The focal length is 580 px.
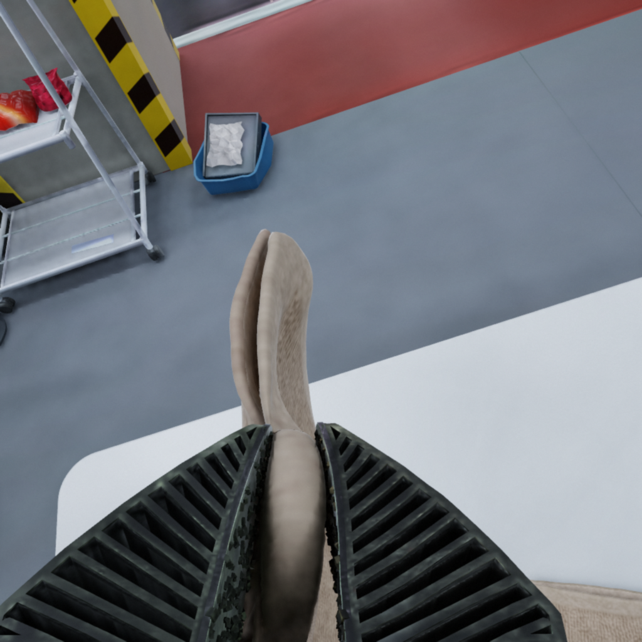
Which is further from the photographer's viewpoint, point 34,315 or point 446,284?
point 34,315

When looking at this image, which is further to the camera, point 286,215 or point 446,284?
point 286,215

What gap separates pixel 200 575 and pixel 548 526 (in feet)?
1.446

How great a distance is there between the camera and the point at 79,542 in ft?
0.269

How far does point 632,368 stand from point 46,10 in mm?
1785

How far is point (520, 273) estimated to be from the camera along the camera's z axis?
1.523 metres

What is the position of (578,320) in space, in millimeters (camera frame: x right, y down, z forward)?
(241, -1, 541)

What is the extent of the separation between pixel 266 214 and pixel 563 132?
3.112 feet

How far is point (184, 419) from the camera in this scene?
1522 millimetres

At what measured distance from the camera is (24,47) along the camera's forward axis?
136.8 cm

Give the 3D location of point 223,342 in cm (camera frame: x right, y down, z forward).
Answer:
(-27.5, 6.1, 163.1)

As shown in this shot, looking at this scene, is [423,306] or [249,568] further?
[423,306]

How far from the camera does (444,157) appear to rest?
182.5 centimetres

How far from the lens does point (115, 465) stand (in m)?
0.573

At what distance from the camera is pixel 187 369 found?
5.281ft

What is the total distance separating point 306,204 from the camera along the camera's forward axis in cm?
185.9

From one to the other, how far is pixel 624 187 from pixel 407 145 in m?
0.660
